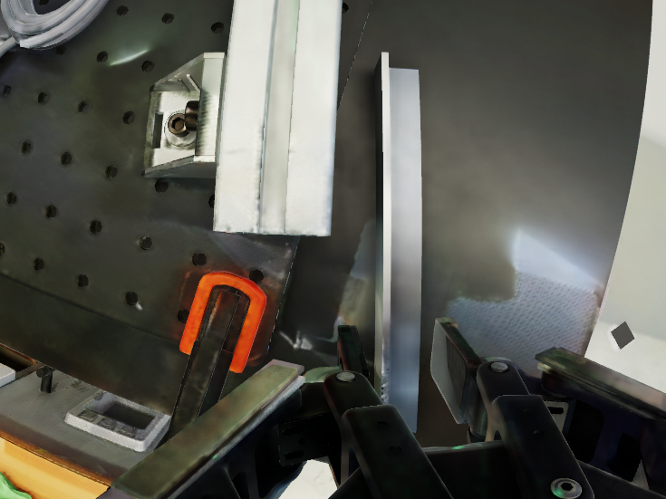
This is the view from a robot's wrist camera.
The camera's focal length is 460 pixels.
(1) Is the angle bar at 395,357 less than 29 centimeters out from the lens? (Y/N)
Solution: Y.
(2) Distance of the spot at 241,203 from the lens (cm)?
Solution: 15.0 centimeters.
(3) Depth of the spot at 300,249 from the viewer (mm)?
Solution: 202 millimeters.
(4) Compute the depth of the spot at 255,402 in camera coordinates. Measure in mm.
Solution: 99 millimeters.
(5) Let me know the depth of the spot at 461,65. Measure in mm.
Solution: 204 millimeters.
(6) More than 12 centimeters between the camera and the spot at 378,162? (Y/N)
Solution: Y.
